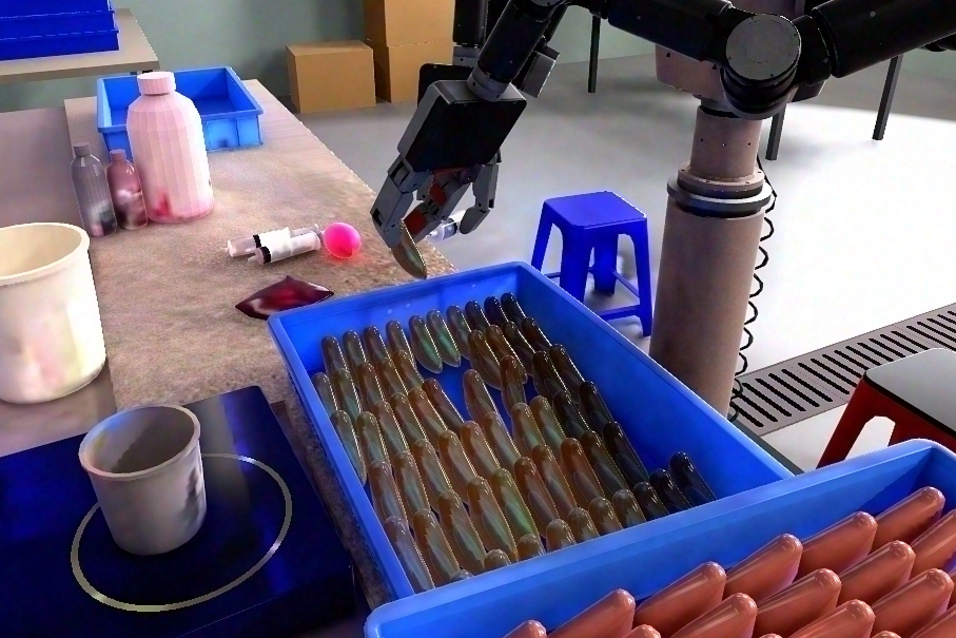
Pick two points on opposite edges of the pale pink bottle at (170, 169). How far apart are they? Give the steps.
True span ≈ 26.3 cm
Edge pixels: (158, 93), (179, 222)
Span in the image = √((179 − 158)² + (222 − 93)²) = 131 px
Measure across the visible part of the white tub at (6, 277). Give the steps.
True span ≈ 26.4 cm
Edge pixels: (5, 226), (40, 401)
Span in the image = √((40 − 5)² + (401 − 226)²) = 178 px
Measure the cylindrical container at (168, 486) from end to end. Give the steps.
True span ≈ 14.6 cm
Edge pixels: (125, 410), (183, 544)
Span in the image = √((183 − 125)² + (544 − 410)²) = 146 px
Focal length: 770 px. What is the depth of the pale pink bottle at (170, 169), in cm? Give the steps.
Distance = focal length × true span ÷ span in the image = 770 × 26.3 ÷ 131 = 154.6 cm
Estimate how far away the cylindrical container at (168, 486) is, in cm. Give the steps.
Distance = focal length × true span ÷ span in the image = 770 × 14.6 ÷ 146 = 77.0 cm
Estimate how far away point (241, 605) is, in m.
0.696
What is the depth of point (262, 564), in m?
0.738
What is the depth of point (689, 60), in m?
1.146
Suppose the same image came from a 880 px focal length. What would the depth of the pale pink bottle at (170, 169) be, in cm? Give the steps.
Distance = focal length × true span ÷ span in the image = 880 × 26.3 ÷ 131 = 176.7 cm
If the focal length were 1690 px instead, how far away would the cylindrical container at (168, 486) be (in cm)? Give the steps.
Distance = focal length × true span ÷ span in the image = 1690 × 14.6 ÷ 146 = 169.0 cm
